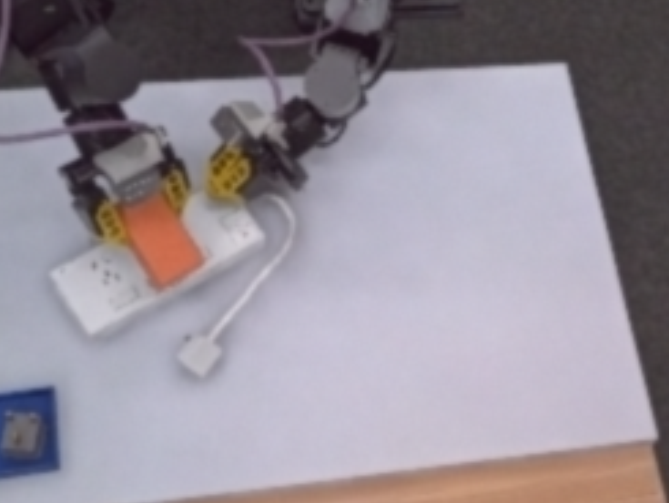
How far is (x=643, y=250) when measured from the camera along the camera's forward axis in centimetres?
222.3

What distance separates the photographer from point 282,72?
7.651 ft

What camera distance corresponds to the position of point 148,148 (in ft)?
4.16

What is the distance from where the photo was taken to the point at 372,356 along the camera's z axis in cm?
143.5

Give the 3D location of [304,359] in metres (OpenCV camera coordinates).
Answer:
(-0.030, 0.115, 1.429)

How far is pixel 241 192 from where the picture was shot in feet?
4.71

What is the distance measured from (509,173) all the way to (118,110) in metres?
0.48

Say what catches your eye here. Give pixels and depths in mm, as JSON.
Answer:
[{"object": "orange box", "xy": [162, 263], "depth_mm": 1353}]

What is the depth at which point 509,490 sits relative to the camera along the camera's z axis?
1400 millimetres

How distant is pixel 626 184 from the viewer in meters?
2.28

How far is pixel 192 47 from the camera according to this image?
7.681 ft

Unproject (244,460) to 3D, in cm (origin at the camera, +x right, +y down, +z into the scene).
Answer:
(-8.9, 21.2, 137.5)
